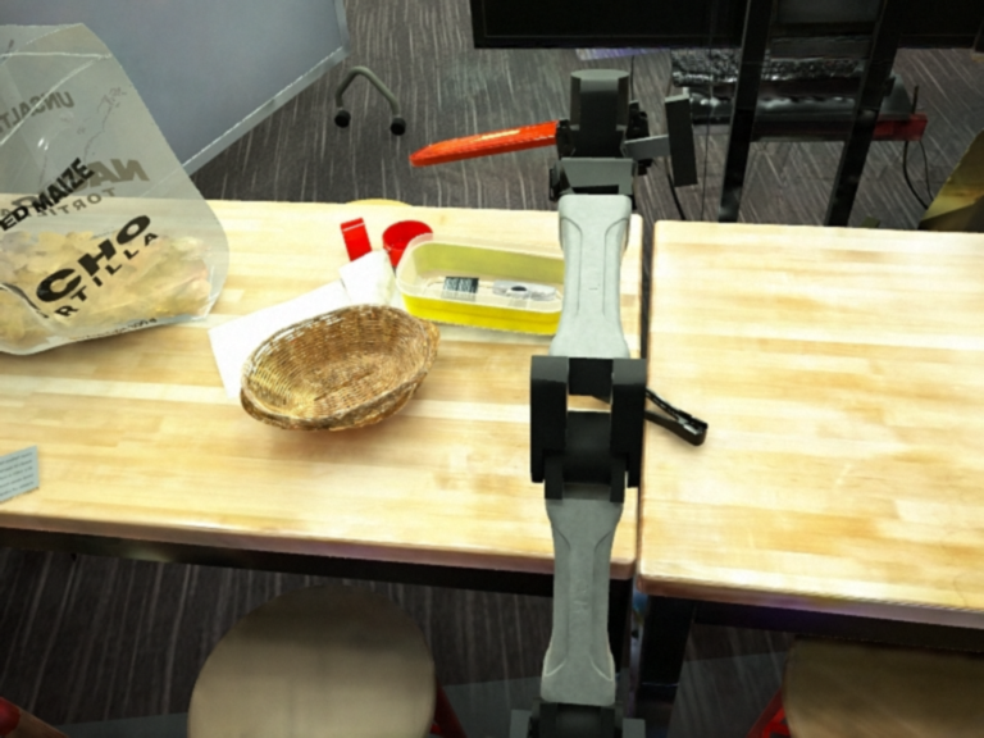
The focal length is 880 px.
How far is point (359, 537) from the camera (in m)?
0.972
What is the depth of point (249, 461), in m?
1.053
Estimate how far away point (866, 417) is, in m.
1.040
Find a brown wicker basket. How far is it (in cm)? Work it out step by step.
Position in the image: (295, 408)
Endpoints: (247, 398), (429, 333)
Size in the image = sqrt((429 - 247)^2 + (398 - 333)^2) = 193 px
True size ≈ 22.7 cm
Depth = focal length * true size / size in the image = 880 * 22.7 / 193 = 103.5 cm
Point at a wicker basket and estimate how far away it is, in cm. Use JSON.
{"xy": [369, 415], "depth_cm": 100.6}
